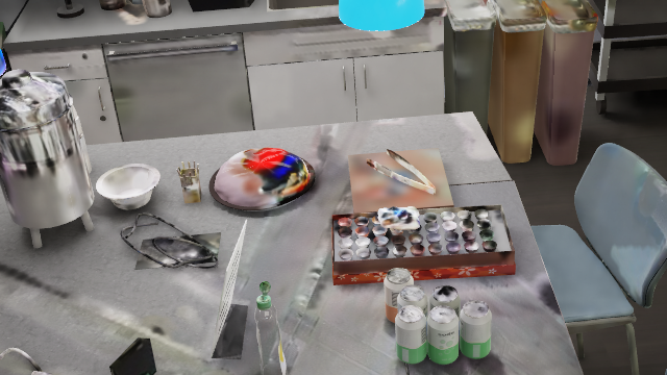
**Question:** Depth reading at the steel coffee urn @ x=28, y=130?
(A) 1.04 meters
(B) 2.25 meters
(C) 4.87 meters
(D) 10.54 meters
**Answer:** B

**Question:** Estimate the distance that separates pixel x=219, y=179 and the green white can @ x=478, y=313.
(A) 2.49 meters
(B) 0.92 meters
(C) 1.52 meters
**Answer:** B

**Question:** Distance of pixel x=90, y=346 from the lens?
(A) 0.22 meters
(B) 0.47 meters
(C) 2.12 meters
(D) 1.00 meters
**Answer:** C

**Question:** How far would I have to move to get from pixel x=90, y=346 to the steel coffee urn @ x=28, y=130 in a straight line?
(A) 0.95 meters
(B) 0.55 meters
(C) 1.65 meters
**Answer:** B

**Question:** Which has the lower depth value, the white bowl @ x=129, y=179 or the green white can @ x=478, y=313?
(A) the white bowl
(B) the green white can
**Answer:** B

**Question:** Relative to pixel x=469, y=271, how far back does pixel x=219, y=179 sit?
(A) 0.35 meters
(B) 0.16 meters
(C) 0.23 meters
(D) 0.10 meters
**Answer:** A

